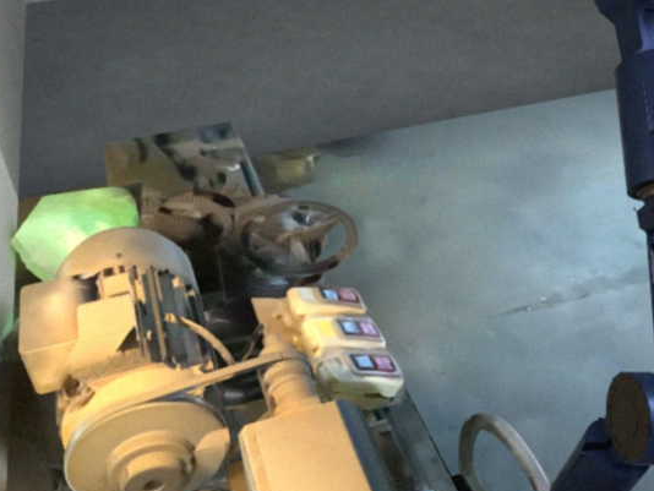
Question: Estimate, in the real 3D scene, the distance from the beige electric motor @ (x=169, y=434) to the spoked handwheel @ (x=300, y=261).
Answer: Roughly 71.7 cm

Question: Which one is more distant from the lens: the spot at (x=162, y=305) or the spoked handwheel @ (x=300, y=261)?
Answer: The spoked handwheel @ (x=300, y=261)

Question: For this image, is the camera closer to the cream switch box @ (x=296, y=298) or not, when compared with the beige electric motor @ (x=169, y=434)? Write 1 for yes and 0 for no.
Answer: 0

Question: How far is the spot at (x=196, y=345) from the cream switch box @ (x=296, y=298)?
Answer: Roughly 17.2 cm

